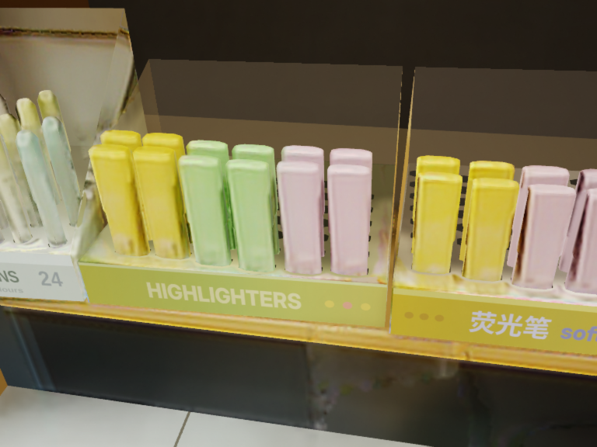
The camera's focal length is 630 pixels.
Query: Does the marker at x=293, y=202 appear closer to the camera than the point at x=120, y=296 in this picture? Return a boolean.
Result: true
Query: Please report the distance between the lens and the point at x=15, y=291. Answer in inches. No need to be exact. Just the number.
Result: 15
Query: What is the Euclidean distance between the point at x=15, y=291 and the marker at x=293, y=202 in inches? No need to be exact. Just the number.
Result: 7
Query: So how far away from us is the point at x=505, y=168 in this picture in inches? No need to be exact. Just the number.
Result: 12
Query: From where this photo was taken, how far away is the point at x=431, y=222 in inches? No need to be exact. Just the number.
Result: 13
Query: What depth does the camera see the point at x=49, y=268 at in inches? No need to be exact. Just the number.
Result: 14
